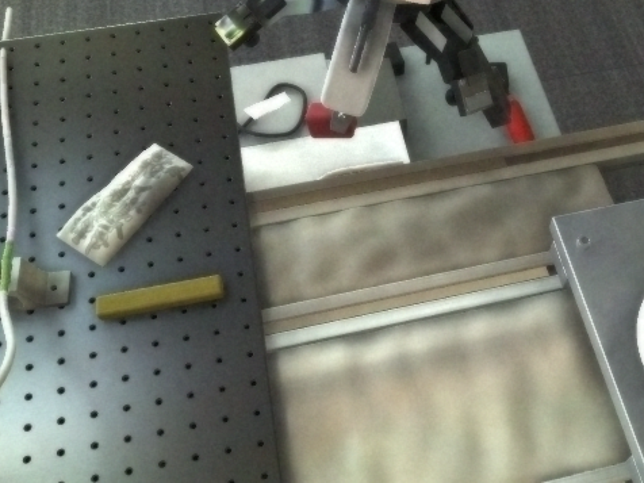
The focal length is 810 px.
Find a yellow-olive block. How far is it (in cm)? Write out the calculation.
Position in the image: (187, 288)
Endpoints: (96, 309), (223, 285)
Size in pixels = √((223 − 96)² + (309 − 285)²) = 129 px
Actual size ≈ 10.6 cm
Depth = focal length × actual size / size in pixels = 810 × 10.6 / 129 = 66.6 cm
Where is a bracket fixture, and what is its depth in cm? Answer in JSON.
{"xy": [34, 282], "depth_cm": 68.3}
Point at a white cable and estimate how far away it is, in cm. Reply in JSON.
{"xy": [4, 283], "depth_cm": 65.2}
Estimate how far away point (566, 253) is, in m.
0.704
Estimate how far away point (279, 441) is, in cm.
65.6
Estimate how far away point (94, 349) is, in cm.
67.3
